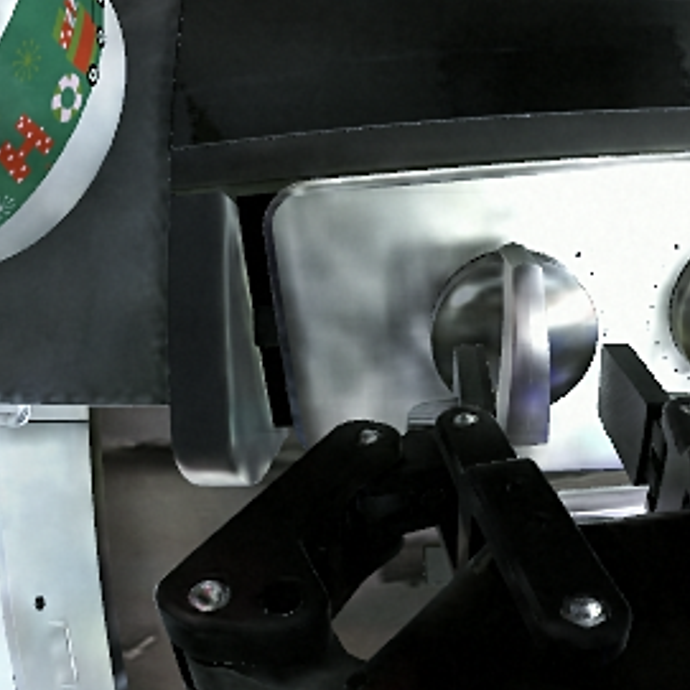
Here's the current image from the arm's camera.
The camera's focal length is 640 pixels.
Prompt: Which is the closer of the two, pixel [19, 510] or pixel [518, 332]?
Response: Pixel [518, 332]

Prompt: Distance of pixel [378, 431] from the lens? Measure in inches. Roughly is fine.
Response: About 5 in

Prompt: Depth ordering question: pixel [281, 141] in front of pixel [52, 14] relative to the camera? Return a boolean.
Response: False

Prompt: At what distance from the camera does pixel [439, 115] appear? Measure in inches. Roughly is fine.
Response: About 7 in

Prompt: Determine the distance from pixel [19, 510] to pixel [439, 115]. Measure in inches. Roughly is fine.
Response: About 32 in

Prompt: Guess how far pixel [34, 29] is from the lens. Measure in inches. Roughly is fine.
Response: About 5 in

